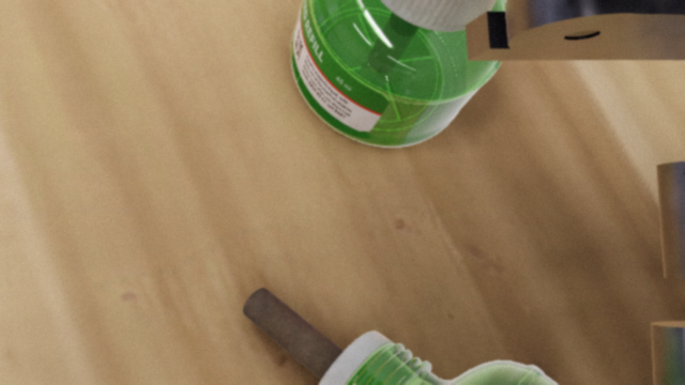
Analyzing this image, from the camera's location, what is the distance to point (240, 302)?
5.89 inches

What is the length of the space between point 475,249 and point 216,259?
0.060 m

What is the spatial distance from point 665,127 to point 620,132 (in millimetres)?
15

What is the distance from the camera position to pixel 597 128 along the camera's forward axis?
19.2 centimetres

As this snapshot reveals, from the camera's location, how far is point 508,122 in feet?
0.608

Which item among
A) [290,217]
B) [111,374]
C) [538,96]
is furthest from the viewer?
[538,96]

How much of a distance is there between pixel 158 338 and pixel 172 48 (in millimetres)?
67

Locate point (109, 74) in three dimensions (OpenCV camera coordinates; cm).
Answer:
(-5.2, -2.6, 16.1)

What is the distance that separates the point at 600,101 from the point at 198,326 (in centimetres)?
12.3

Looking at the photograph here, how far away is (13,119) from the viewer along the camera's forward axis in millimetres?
151

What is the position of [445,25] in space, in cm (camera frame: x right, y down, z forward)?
(2.0, -3.2, 13.9)

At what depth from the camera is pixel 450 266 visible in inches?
6.51

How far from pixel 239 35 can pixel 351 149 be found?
0.038m

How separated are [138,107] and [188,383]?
61mm

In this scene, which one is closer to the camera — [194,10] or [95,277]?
[95,277]

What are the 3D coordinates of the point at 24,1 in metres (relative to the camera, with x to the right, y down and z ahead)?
(-0.071, -0.043, 0.162)

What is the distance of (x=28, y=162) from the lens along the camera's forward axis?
0.149 m

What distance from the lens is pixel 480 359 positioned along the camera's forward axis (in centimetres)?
15.9

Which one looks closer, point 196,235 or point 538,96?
point 196,235

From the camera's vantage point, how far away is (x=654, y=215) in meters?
0.187

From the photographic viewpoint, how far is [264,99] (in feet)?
0.554

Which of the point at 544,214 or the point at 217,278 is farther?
the point at 544,214

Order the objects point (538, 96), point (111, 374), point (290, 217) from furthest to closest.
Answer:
1. point (538, 96)
2. point (290, 217)
3. point (111, 374)
